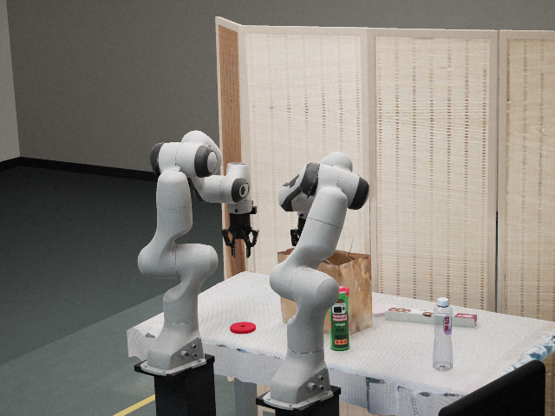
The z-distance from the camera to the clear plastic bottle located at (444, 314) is 3.77 m.
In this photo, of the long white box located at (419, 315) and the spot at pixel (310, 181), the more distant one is the long white box located at (419, 315).
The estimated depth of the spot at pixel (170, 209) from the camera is 3.78 m.
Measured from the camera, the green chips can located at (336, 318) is 3.98 m away.
